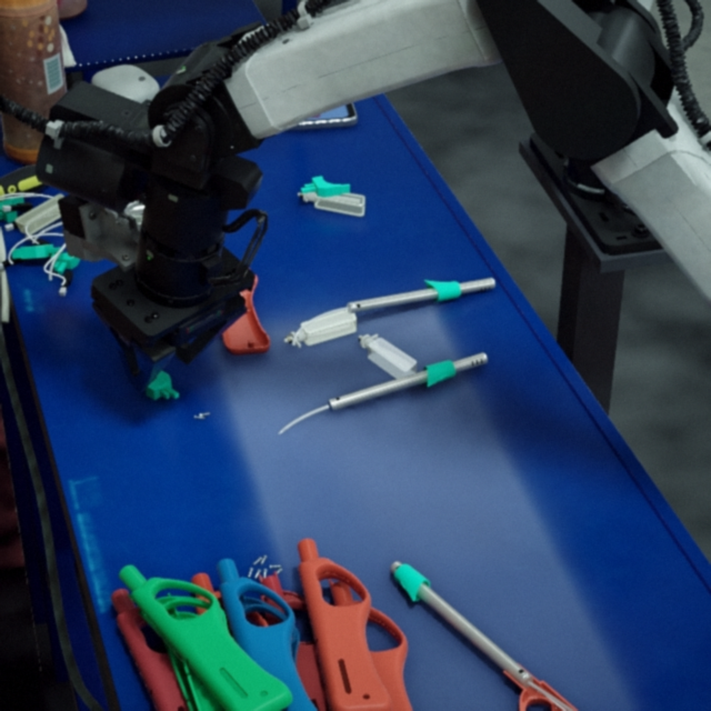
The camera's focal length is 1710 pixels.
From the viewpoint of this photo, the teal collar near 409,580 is 1.093 metres away.
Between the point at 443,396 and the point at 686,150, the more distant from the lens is the point at 443,396.
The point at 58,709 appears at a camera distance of 2.005 metres.
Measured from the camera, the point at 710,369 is 2.544 metres away.
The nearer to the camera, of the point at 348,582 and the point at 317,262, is the point at 348,582.
